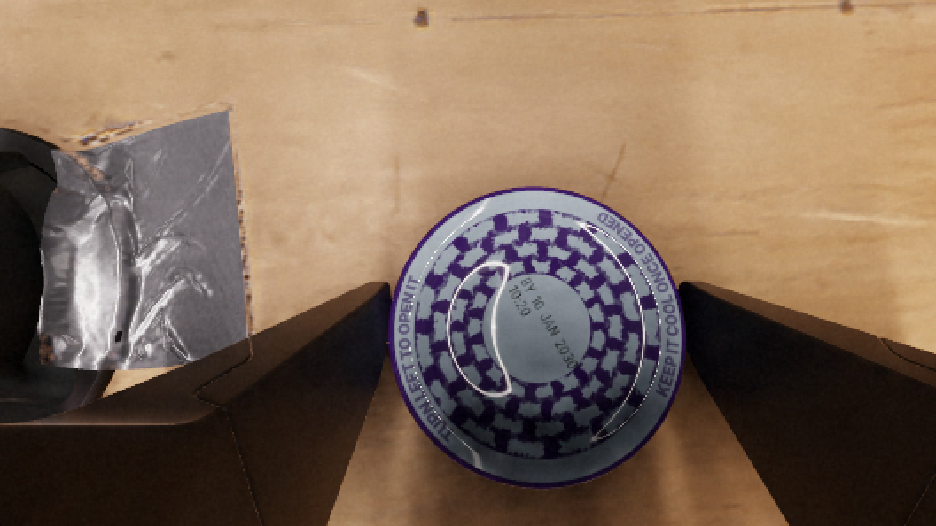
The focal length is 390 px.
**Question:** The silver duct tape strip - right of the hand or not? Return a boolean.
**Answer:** false

